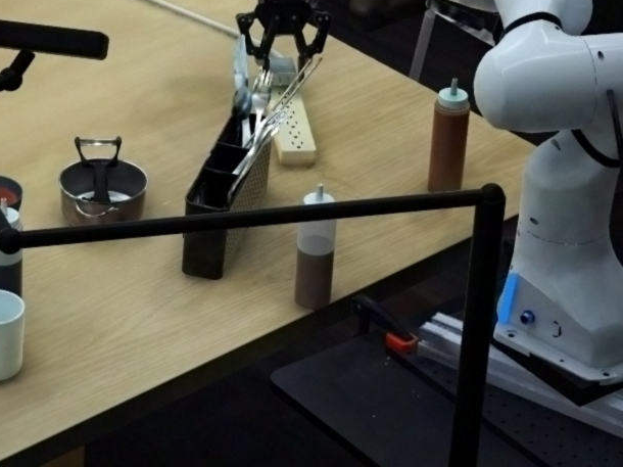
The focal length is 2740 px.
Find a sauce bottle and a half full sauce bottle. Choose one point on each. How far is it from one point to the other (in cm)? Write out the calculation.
Sauce bottle: at (450, 134), depth ≈ 374.9 cm
Half full sauce bottle: at (312, 236), depth ≈ 348.9 cm
Offset in the image plane ≈ 23.8 cm
Depth offset = 374.9 - 348.9 = 26.0 cm
Distance = sqrt(offset in the image plane^2 + depth offset^2) = sqrt(23.8^2 + 26.0^2) = 35.2 cm
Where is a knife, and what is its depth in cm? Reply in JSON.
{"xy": [239, 53], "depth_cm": 378.3}
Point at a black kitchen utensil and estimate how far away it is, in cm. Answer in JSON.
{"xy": [100, 168], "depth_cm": 372.4}
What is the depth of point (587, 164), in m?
3.27
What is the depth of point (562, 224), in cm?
329.4
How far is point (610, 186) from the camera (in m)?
3.29
